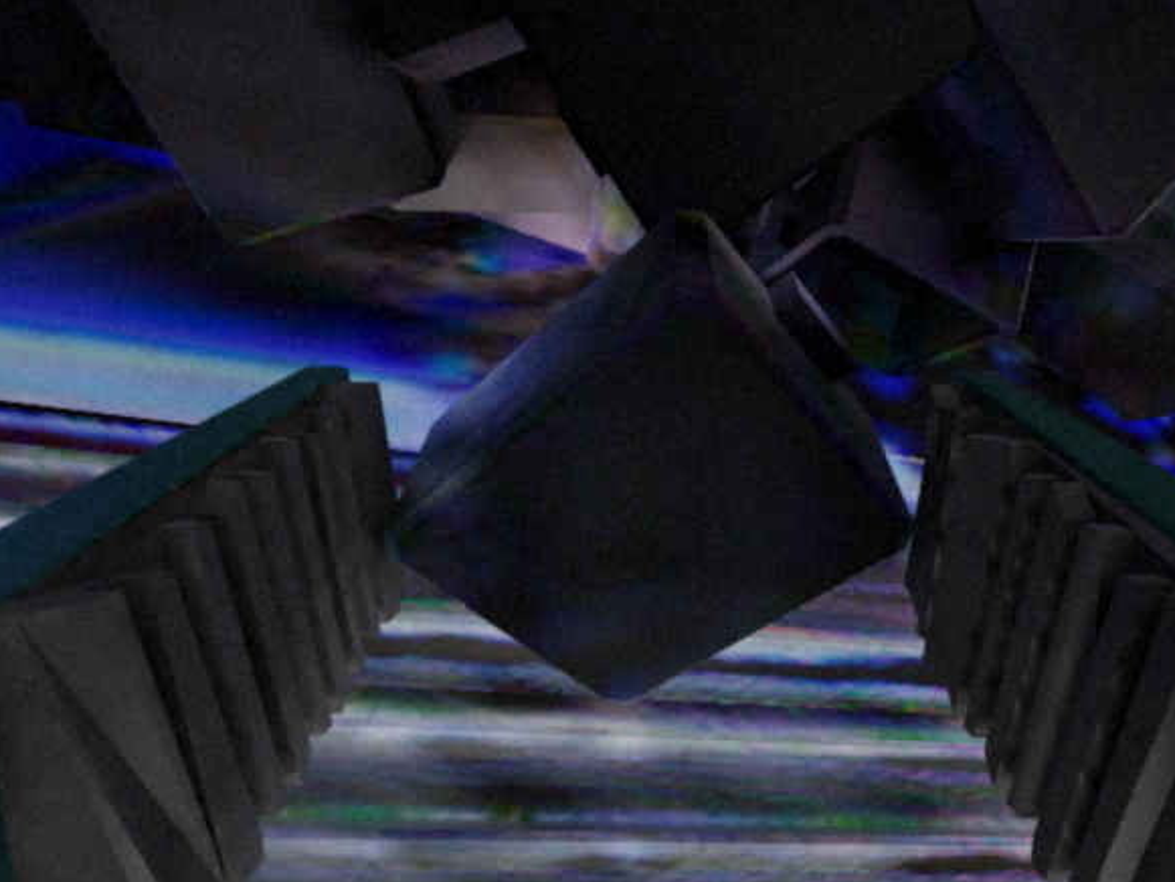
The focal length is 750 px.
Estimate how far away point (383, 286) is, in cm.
14.4
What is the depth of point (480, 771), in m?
0.12
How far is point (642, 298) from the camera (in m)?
0.06
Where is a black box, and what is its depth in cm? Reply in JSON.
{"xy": [702, 401], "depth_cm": 6.0}
